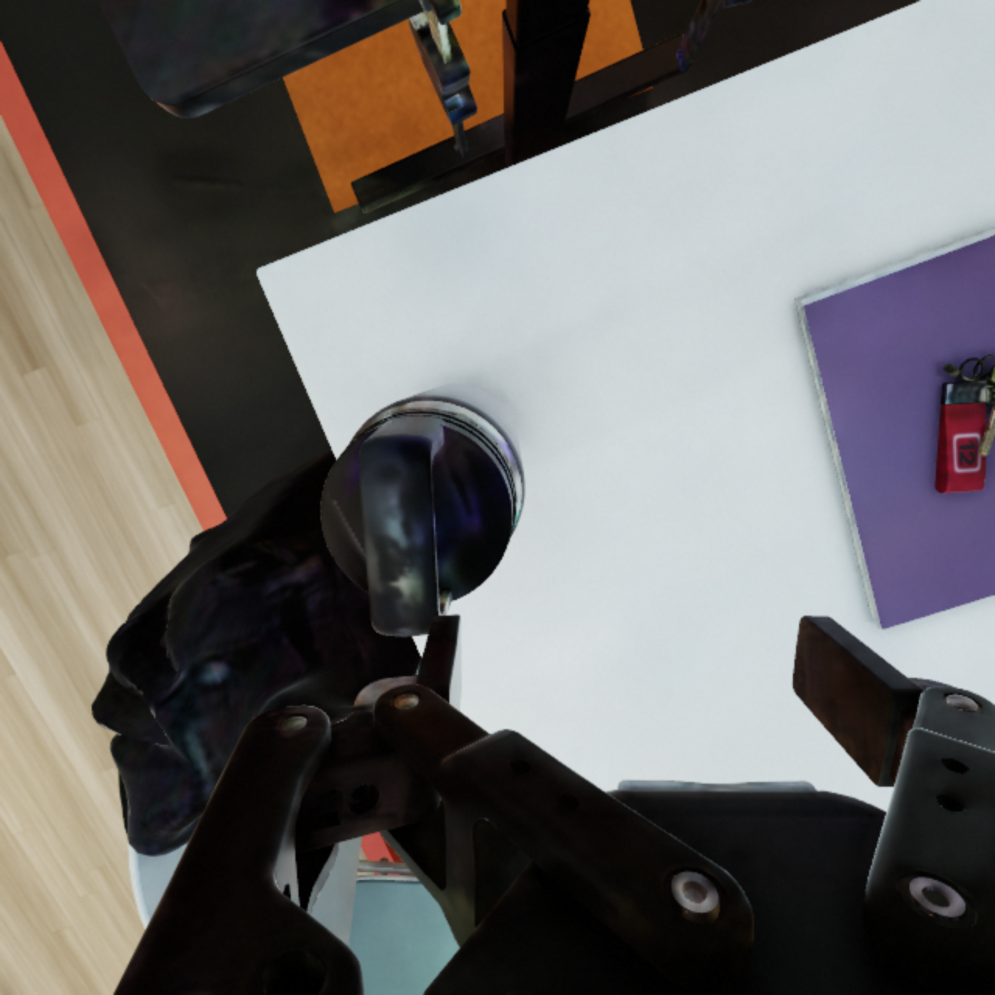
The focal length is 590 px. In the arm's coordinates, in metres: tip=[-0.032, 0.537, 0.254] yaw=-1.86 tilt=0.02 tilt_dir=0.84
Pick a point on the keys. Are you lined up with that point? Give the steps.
Keys: at (955, 474)
Going straight down, the gripper lands at: (544, 456)
Error right in the picture ≈ 0.300 m
Error up in the picture ≈ -0.010 m
Picture right, in the arm's axes = (cos(yaw), sin(yaw)) = (cos(-1.86), sin(-1.86)) = (-0.285, -0.958)
Picture up, in the arm's axes = (-sin(yaw), cos(yaw)) = (0.958, -0.285)
Move = error right * picture right + error up * picture up = 0.300 * (-0.285, -0.958) + (-0.010) * (0.958, -0.285) = (-0.095, -0.285) m
Target = tip + move = (-0.032, 0.537) + (-0.095, -0.285) = (-0.127, 0.252) m
Length of the move = sqrt((-0.095)^2 + (-0.285)^2) = 0.300 m
Lined up (within 0.02 m)? 0.300 >= 0.02, so no
